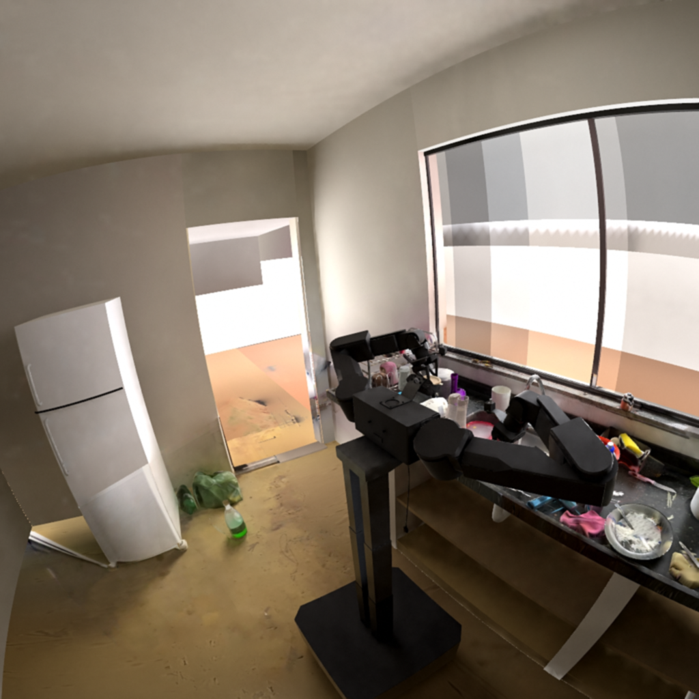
camera distance difference the bottle at (233,519) vs the white fridge at (77,366): 2.0 ft
farther from camera (the spot at (613,598) vs the green plastic bag at (229,493)): the green plastic bag at (229,493)
depth reading for the round plate at (644,518): 2.1 ft
est. distance the pink cloth at (589,525) to the green plastic bag at (229,493): 8.2 ft
the spot at (517,596) observed depth: 4.5 ft
depth reading for the pink cloth at (589,525): 2.3 ft
camera-to-spot at (288,216) distance: 8.8 ft
